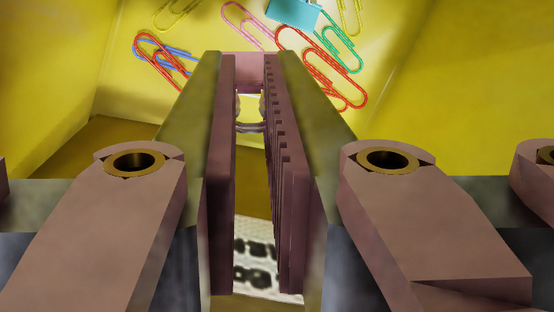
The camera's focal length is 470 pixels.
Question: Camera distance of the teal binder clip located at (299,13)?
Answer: 17.6 centimetres

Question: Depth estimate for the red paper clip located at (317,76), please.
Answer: 19.1 centimetres

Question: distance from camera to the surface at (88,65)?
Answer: 16.8 centimetres

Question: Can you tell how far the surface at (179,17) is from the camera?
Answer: 18.2 centimetres

